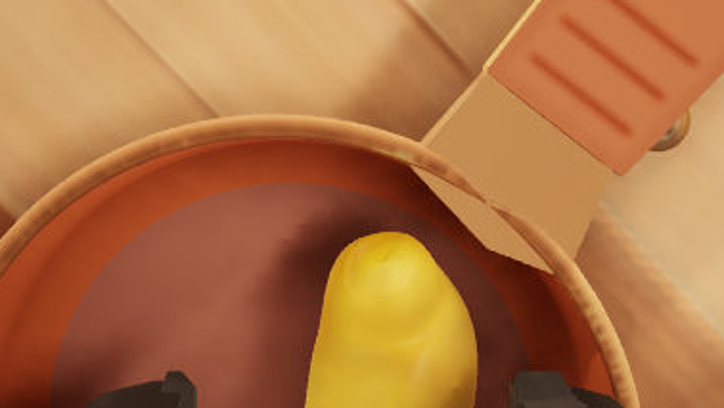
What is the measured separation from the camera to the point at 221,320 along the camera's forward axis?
0.559 ft

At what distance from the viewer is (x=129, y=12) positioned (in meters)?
0.166

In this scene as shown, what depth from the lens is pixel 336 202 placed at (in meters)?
0.168

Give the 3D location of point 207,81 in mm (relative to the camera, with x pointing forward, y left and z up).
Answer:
(167, 21, 17)

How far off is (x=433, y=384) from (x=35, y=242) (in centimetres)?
5.2

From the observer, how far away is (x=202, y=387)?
0.564 ft

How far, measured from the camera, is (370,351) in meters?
0.150

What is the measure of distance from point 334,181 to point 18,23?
0.048 metres

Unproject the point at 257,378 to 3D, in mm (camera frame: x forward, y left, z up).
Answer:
(172, 15, -25)

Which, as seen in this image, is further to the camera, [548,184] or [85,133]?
[85,133]

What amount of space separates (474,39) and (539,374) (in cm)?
4.9

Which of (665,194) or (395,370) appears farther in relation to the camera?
(665,194)

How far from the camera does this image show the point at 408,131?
0.553 ft

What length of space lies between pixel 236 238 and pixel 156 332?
0.058 ft

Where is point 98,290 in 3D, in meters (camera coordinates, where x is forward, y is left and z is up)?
(0.170, 0.037, -0.012)

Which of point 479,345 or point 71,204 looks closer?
point 71,204

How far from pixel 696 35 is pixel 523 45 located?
0.020m

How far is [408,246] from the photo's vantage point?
0.483 feet

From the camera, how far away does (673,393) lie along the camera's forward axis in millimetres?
175

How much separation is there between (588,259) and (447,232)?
0.021 metres

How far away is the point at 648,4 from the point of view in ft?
0.454
